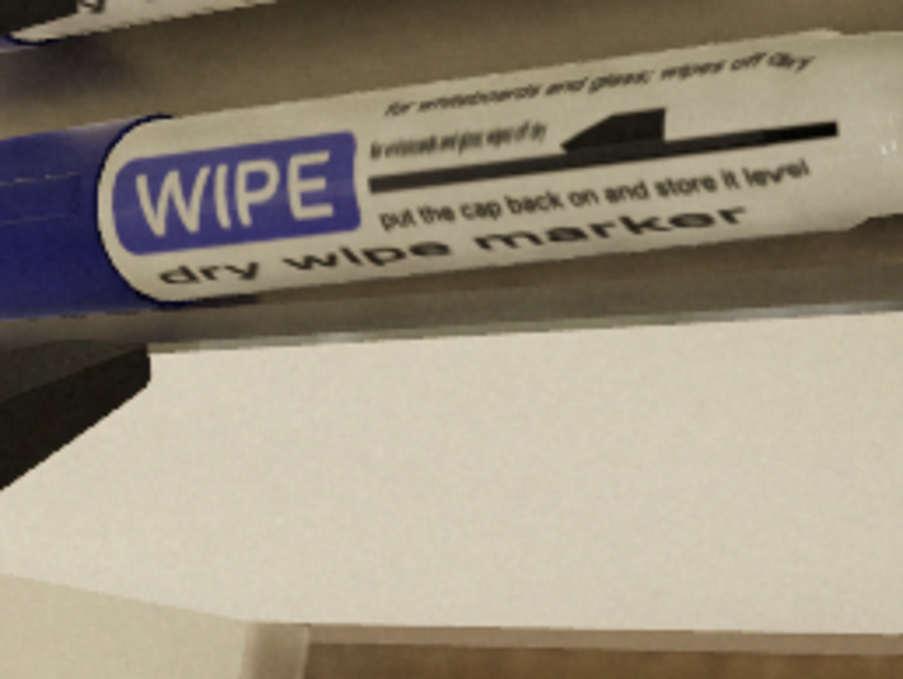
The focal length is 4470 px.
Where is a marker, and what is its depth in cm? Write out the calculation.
Position in the image: (789, 173)
Edges: (494, 74), (515, 265)
Apparent span = sqrt((515 - 494)**2 + (265 - 74)**2) = 192 px
Actual span ~ 1.7 cm
Distance from the camera = focal length * actual span / apparent span = 4470 * 1.7 / 192 = 39.6 cm
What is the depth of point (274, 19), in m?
0.442
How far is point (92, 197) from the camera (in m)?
0.429
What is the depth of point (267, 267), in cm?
41.4
